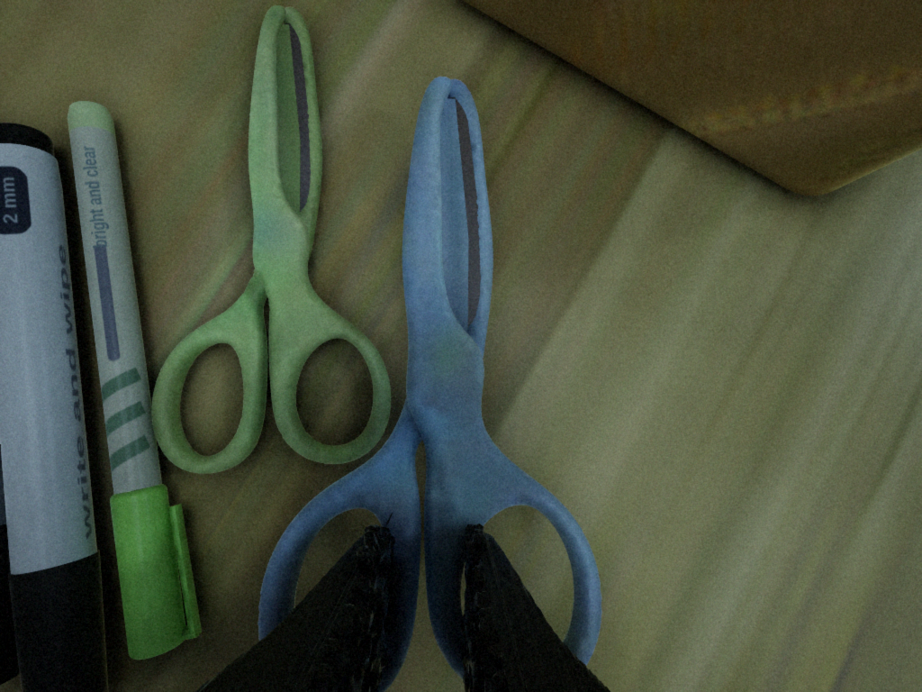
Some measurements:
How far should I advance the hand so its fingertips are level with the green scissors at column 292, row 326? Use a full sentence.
The green scissors at column 292, row 326 lie ahead of the gripper tips, along the gripper axis, by 5.3 centimetres.

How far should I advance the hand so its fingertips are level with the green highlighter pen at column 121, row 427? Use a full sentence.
The green highlighter pen at column 121, row 427 lies ahead of the gripper tips, along the gripper axis, by 3.6 centimetres.

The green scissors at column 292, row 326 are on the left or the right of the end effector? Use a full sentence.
Horizontally, the green scissors at column 292, row 326 are offset from the gripper to the left.

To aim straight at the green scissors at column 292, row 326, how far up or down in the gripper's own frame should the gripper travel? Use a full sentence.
Aligning the fingers with the green scissors at column 292, row 326, as seen in the wrist camera, takes a vertical move of 2.6 centimetres up.

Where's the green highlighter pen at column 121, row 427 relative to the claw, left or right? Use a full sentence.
The lateral correction needed for the green highlighter pen at column 121, row 427 is to the left.

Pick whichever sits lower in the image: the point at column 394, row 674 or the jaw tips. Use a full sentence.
The point at column 394, row 674 is lower in the image.

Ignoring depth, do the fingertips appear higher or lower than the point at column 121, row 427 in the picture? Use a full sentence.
In the picture, the fingertips appear lower than the point at column 121, row 427.

